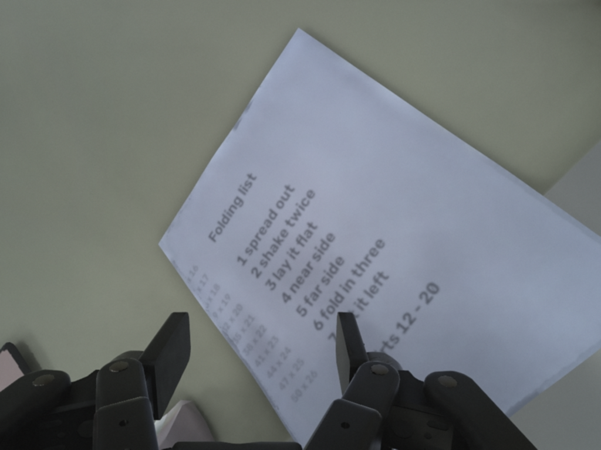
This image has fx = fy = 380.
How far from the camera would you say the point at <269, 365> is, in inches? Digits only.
8.5
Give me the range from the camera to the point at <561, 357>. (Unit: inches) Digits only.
6.8
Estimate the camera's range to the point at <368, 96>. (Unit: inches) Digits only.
7.9
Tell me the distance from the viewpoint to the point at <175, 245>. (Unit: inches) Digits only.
9.4
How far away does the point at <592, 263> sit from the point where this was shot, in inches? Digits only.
6.7
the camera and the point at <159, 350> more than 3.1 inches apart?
yes
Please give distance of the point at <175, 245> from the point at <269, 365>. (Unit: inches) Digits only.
3.7
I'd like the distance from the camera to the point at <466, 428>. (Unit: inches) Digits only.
3.6
